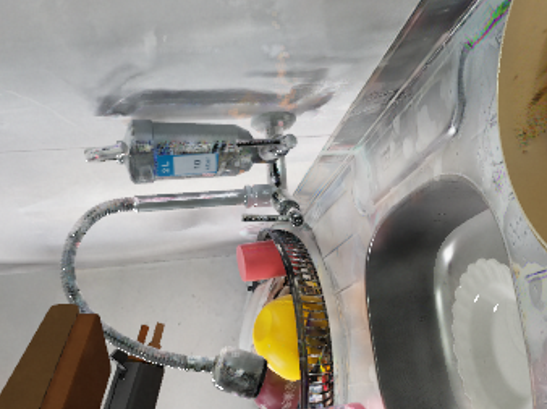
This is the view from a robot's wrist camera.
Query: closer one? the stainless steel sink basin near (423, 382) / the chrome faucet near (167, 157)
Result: the chrome faucet
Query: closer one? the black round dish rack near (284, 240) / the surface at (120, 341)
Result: the surface at (120, 341)
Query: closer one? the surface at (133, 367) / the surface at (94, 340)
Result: the surface at (94, 340)
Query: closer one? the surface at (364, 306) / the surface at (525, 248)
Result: the surface at (525, 248)
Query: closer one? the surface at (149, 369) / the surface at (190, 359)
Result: the surface at (190, 359)
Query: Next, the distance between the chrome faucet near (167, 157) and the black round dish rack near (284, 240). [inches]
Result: 20.9 inches
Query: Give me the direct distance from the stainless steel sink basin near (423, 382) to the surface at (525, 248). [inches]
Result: 17.4 inches
